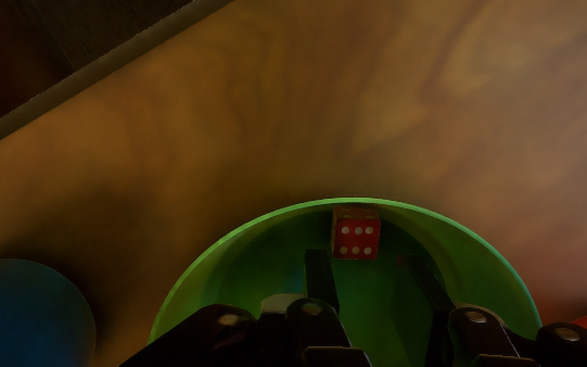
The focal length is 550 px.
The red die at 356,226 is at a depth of 7 inches.
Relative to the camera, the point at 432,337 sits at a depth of 5 inches.
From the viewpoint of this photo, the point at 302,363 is 4 inches away.
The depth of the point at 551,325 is 5 inches.
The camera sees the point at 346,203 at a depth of 8 inches.
